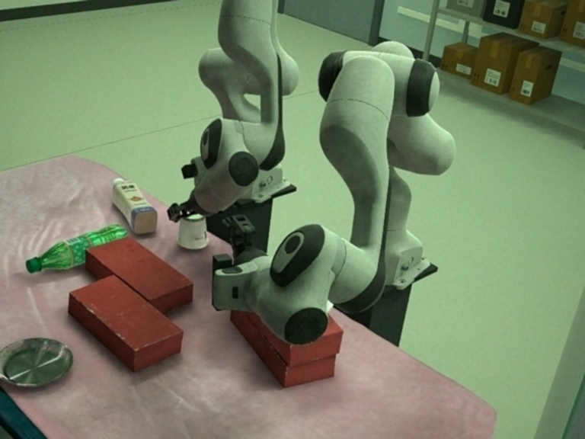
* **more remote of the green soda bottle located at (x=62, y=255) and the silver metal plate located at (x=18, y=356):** the green soda bottle
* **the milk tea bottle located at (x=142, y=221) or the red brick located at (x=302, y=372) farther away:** the milk tea bottle
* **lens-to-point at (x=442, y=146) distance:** 1.73 metres
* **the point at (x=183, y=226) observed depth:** 1.93 metres
